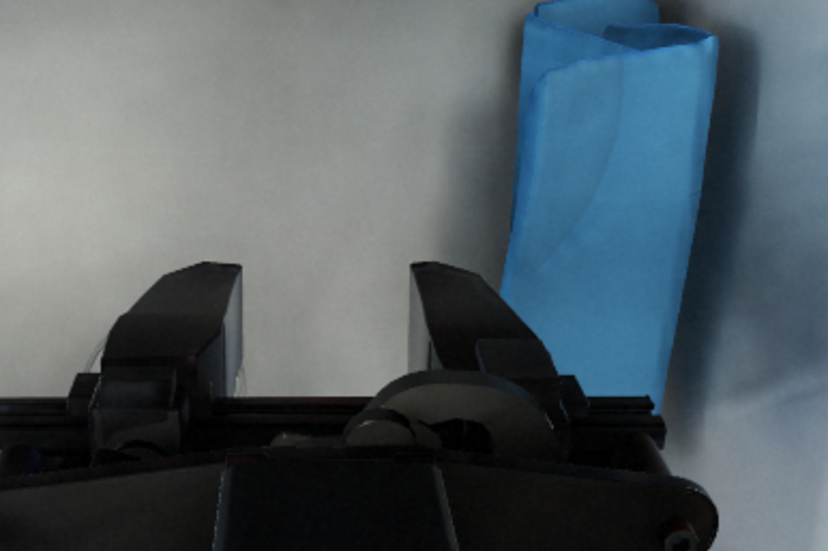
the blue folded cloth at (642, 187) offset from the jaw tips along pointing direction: 18 mm
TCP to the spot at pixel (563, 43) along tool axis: 36 mm
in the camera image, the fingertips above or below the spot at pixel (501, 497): above
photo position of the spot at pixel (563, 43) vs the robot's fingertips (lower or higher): higher
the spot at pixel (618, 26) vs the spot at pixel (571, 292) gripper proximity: the spot at pixel (571, 292)
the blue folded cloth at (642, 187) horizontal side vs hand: right
